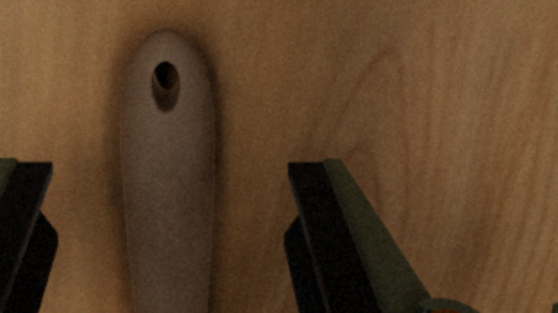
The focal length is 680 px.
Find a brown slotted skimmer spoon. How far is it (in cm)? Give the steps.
Pixel: (180, 277)
Opposite edges: (123, 189), (213, 189)
Span in the image = 213 - 123 = 90 px
True span ≈ 2.3 cm
Distance from the camera = focal length × true span / span in the image = 680 × 2.3 / 90 = 17.4 cm
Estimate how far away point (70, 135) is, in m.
0.186
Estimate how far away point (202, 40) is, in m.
0.177
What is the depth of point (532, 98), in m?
0.184
